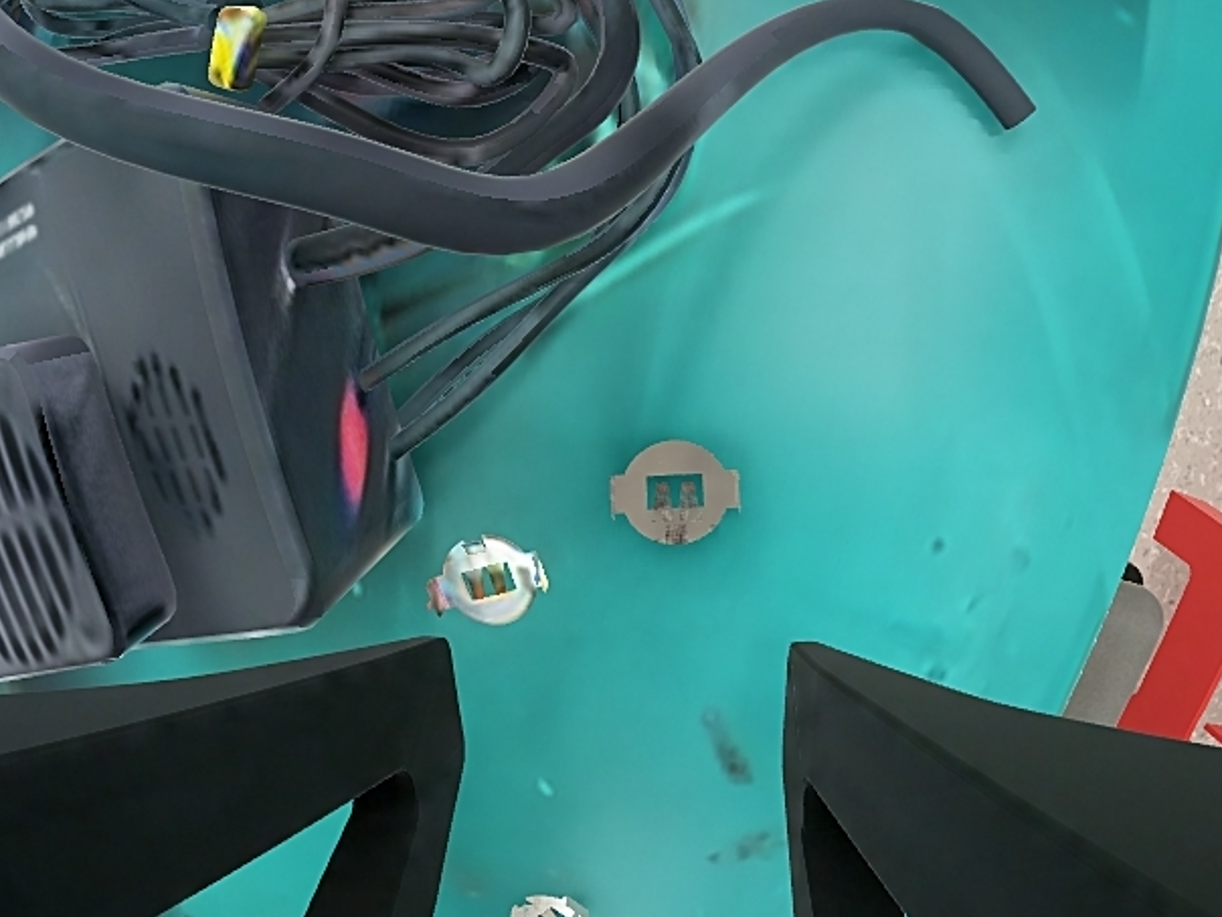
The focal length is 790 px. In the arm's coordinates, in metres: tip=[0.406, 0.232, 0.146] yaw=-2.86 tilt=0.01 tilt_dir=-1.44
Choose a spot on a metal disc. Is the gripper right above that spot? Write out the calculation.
Metal disc: at (579, 913)
Going straight down, the gripper lands at: (648, 522)
Gap right in the picture: about -0.019 m
Gap up in the picture: about -0.097 m
Picture right, in the arm's axes = (cos(yaw), sin(yaw)) = (cos(-2.86), sin(-2.86)) = (-0.961, -0.278)
Picture up, in the arm's axes = (-sin(yaw), cos(yaw)) = (0.278, -0.961)
Move = gap right * picture right + gap up * picture up = -0.019 * (-0.961, -0.278) + (-0.097) * (0.278, -0.961) = (-0.009, 0.098) m
Target = tip + move = (0.406, 0.232) + (-0.009, 0.098) = (0.397, 0.330) m
Length of the move = sqrt((-0.009)^2 + 0.098^2) = 0.098 m
Lined up (within 0.02 m)? 0.098 >= 0.02, so no
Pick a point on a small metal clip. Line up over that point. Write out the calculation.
Small metal clip: at (690, 519)
Going straight down, the gripper lands at: (648, 522)
Gap right in the picture: about 0.007 m
Gap up in the picture: about 0.000 m
Picture right, in the arm's axes = (cos(yaw), sin(yaw)) = (cos(-2.86), sin(-2.86)) = (-0.961, -0.278)
Picture up, in the arm's axes = (-sin(yaw), cos(yaw)) = (0.278, -0.961)
Move = gap right * picture right + gap up * picture up = 0.007 * (-0.961, -0.278) + 0.000 * (0.278, -0.961) = (-0.007, -0.002) m
Target = tip + move = (0.406, 0.232) + (-0.007, -0.002) = (0.399, 0.230) m
Length of the move = sqrt((-0.007)^2 + (-0.002)^2) = 0.007 m
Lined up before the move (within 0.02 m)? 0.007 < 0.02, so yes
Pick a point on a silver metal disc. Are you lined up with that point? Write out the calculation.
Silver metal disc: at (525, 567)
Going straight down, the gripper lands at: (648, 522)
Gap right in the picture: about -0.023 m
Gap up in the picture: about -0.012 m
Picture right, in the arm's axes = (cos(yaw), sin(yaw)) = (cos(-2.86), sin(-2.86)) = (-0.961, -0.278)
Picture up, in the arm's axes = (-sin(yaw), cos(yaw)) = (0.278, -0.961)
Move = gap right * picture right + gap up * picture up = -0.023 * (-0.961, -0.278) + (-0.012) * (0.278, -0.961) = (0.019, 0.018) m
Target = tip + move = (0.406, 0.232) + (0.019, 0.018) = (0.425, 0.250) m
Length of the move = sqrt(0.019^2 + 0.018^2) = 0.026 m
Lined up (within 0.02 m)? 0.026 >= 0.02, so no
